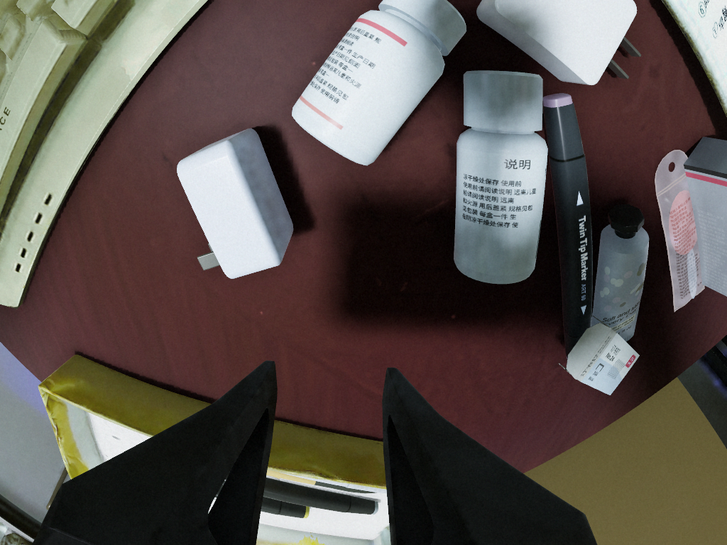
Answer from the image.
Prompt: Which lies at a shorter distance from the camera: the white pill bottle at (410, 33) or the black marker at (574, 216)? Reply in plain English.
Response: the white pill bottle

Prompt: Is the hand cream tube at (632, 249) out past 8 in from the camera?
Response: no

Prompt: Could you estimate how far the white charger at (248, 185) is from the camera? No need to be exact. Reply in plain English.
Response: Close to 5 in.

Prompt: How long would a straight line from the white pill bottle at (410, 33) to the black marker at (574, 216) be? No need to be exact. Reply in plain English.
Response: Estimated: 4 in.

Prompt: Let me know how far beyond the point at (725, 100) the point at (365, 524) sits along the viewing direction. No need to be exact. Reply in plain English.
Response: It's 8 in deeper.

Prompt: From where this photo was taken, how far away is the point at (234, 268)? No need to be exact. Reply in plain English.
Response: Estimated at 5 in.

